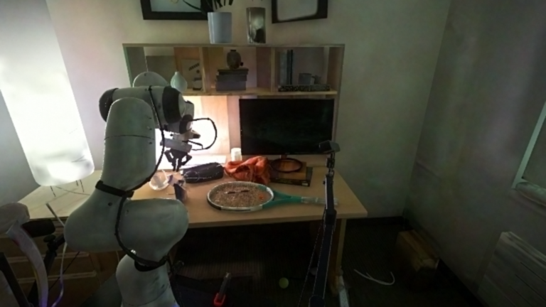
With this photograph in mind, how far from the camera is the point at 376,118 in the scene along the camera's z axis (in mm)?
2000

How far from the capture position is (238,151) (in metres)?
1.723

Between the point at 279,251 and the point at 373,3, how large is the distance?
1888 mm

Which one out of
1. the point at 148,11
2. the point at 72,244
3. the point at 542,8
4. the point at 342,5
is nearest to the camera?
the point at 72,244

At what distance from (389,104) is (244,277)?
1650 millimetres

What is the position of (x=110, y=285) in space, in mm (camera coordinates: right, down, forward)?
(-553, 449, 895)

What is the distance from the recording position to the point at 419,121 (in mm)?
2044

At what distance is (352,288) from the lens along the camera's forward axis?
178.0 centimetres

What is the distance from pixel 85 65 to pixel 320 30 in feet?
5.006

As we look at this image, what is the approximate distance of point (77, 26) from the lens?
159.0 cm

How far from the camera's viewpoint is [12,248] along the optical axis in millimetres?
1326

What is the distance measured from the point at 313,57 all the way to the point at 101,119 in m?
1.507

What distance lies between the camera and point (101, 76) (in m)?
1.708

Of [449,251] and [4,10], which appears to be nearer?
[4,10]

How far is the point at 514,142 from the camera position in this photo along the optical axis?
1.351 m

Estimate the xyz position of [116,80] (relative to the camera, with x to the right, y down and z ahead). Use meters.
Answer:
(-1.029, -0.478, 1.726)

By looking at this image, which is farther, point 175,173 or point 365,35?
point 365,35
